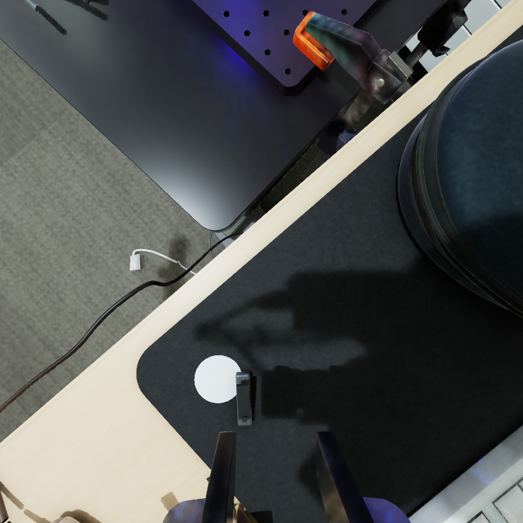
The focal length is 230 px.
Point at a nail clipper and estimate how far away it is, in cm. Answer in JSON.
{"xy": [246, 400], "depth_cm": 17.1}
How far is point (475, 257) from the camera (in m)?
0.14
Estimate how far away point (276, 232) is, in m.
0.19
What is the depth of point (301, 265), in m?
0.19
